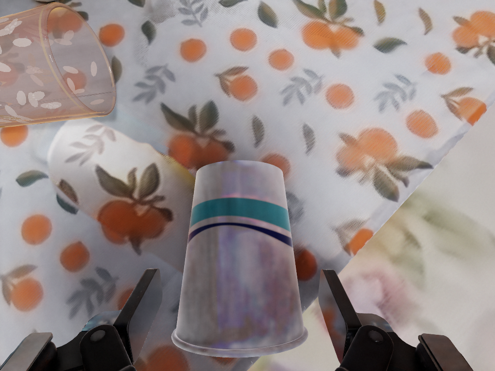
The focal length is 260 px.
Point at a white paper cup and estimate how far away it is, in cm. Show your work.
Pixel: (228, 278)
Endpoints: (240, 160), (240, 357)
Span in the image = 357 − 160 = 197 px
Real span ≈ 8.6 cm
Depth = focal length × real span ÷ span in the image = 260 × 8.6 ÷ 197 = 11.4 cm
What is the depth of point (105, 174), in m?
0.186
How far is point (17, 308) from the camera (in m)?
0.170
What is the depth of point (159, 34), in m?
0.206
